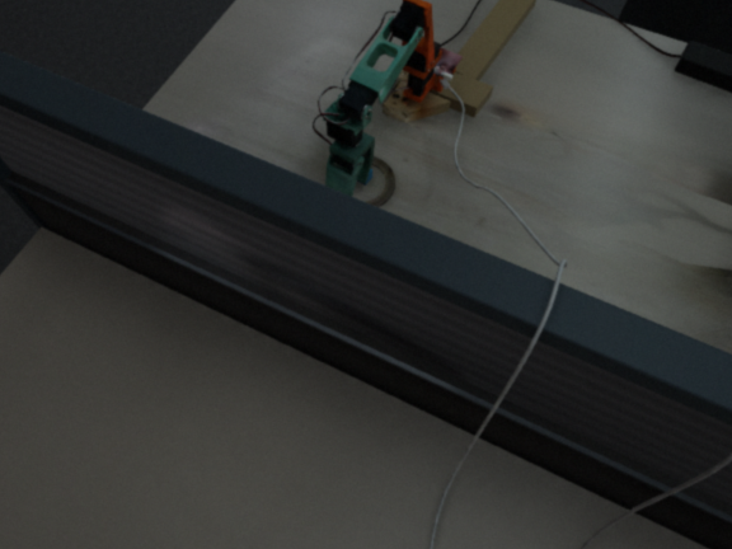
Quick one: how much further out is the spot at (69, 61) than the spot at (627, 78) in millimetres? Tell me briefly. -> The spot at (69, 61) is 1007 mm farther back.
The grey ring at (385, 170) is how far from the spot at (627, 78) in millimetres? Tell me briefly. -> It comes to 451 mm.
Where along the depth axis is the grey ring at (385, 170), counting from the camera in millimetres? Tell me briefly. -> The grey ring at (385, 170) sits about 936 mm away.
